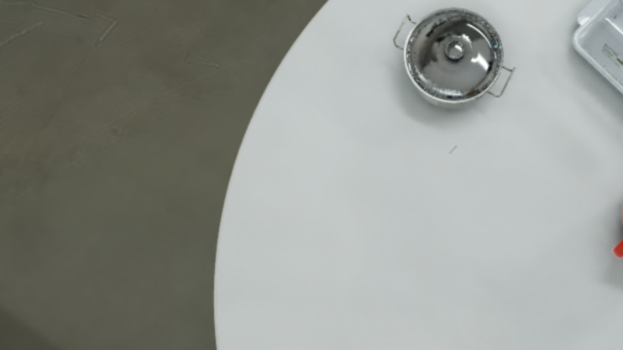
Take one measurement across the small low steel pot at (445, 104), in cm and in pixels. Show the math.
True size ≈ 10.3 cm
Edges: (434, 10), (475, 102)
Apparent size = √((475 - 434)² + (102 - 10)²) = 101 px
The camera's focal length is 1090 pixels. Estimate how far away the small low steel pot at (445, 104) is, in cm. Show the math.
Depth = focal length × true size / apparent size = 1090 × 10.3 / 101 = 111.2 cm
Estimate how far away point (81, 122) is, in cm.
184.9
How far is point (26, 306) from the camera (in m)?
1.784
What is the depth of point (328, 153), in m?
1.096
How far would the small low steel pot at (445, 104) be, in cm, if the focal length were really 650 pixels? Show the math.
Depth = focal length × true size / apparent size = 650 × 10.3 / 101 = 66.3 cm
